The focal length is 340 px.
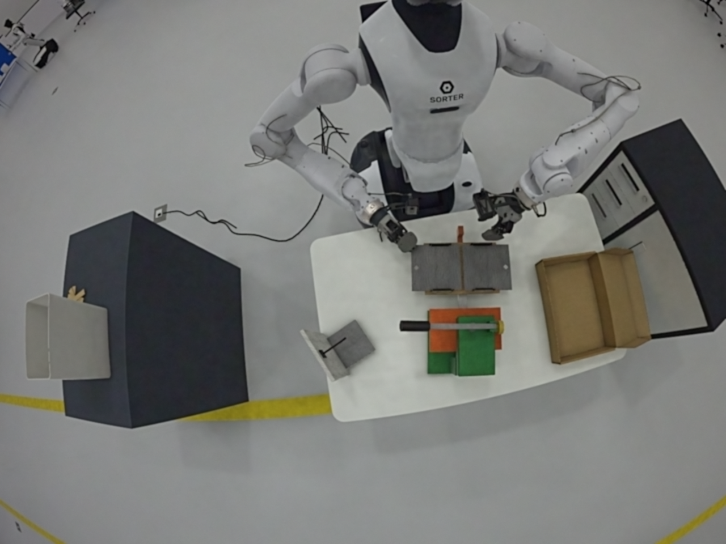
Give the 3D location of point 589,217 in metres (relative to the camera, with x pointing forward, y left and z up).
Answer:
(0.984, -0.790, 0.189)

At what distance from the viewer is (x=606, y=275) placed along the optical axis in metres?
0.884

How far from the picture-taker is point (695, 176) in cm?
75.8

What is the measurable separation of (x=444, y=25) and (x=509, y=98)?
1.694m

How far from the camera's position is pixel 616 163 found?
0.901m

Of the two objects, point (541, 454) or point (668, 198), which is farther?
point (541, 454)

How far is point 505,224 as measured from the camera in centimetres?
78.6

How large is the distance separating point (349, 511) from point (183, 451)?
107.5 centimetres

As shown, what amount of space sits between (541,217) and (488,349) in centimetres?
52.9

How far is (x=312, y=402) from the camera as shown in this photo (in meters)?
1.642

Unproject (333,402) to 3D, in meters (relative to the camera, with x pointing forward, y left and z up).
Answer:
(0.976, 0.091, -0.400)

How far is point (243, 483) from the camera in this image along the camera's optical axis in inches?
62.32

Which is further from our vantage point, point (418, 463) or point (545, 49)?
point (418, 463)

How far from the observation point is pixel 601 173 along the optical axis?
1008 millimetres

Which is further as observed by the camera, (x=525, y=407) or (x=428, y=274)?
(x=525, y=407)

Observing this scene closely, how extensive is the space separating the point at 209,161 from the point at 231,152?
7.30 inches

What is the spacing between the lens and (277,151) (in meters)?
0.889
